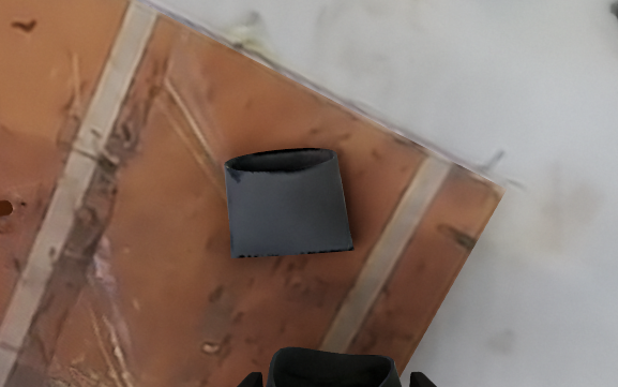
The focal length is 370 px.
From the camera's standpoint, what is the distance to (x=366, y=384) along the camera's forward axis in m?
0.10

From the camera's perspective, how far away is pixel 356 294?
0.13 m

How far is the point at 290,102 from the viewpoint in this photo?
12.7 cm

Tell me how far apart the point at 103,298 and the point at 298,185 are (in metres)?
0.09

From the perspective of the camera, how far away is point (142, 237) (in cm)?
13.4

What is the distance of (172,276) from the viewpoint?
5.32 inches

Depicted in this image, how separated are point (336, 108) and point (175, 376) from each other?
11.5cm

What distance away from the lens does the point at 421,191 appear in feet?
0.41

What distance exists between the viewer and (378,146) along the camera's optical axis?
12.6 cm

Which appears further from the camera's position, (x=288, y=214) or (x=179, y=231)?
(x=179, y=231)

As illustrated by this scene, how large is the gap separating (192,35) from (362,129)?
0.211ft

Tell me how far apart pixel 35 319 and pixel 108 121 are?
7.8 cm

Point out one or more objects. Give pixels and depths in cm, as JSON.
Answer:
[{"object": "dark sleeve", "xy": [303, 214], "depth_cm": 11.3}]

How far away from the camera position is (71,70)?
0.13 meters

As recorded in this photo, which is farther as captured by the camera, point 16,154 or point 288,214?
point 16,154

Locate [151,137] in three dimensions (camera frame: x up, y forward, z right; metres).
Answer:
(0.019, 0.131, -0.053)

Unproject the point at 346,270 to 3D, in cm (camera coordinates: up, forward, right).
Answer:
(-2.8, 13.1, 1.4)
